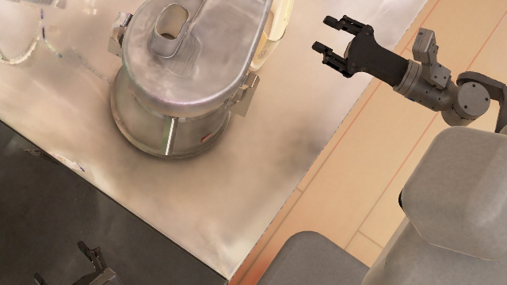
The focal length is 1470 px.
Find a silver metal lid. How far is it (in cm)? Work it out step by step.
Position in the image: (168, 80)
Endpoints: (121, 56), (254, 56)
Size in pixels = 254 - 121 = 133 px
True size ~ 20.6 cm
Distance from the camera = focal length * true size / size in pixels = 1470 * 20.6 / 133 = 227.7 cm
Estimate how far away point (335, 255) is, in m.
3.087
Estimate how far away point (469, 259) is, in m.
1.993
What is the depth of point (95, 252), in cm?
216.0
